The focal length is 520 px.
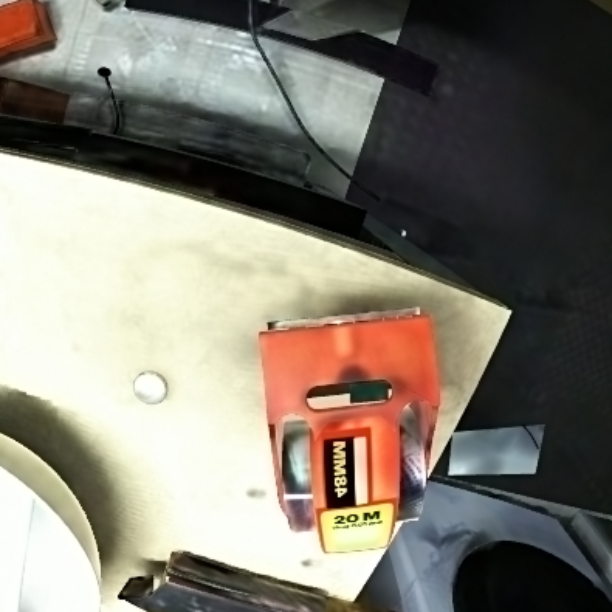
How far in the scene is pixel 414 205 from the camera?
1127 mm

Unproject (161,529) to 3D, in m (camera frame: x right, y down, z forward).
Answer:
(-0.072, 0.112, 0.236)

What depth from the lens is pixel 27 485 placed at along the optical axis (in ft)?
0.551

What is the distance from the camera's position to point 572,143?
1091 millimetres

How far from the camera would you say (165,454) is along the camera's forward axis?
223mm

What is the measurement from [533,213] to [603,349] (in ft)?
1.474

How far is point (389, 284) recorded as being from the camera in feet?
0.673

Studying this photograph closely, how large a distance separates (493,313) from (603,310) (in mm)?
1245

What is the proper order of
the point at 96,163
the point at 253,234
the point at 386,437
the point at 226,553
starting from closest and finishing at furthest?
the point at 386,437, the point at 253,234, the point at 226,553, the point at 96,163

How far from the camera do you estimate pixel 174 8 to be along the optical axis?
34.65 inches

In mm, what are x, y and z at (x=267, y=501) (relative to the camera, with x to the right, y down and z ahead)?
(-18, 93, 233)

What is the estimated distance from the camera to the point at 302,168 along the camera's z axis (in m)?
0.643

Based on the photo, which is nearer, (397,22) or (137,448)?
(137,448)

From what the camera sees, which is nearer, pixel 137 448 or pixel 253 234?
pixel 253 234

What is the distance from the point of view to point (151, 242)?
0.195m

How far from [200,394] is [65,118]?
0.643m

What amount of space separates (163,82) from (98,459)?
98.9 cm
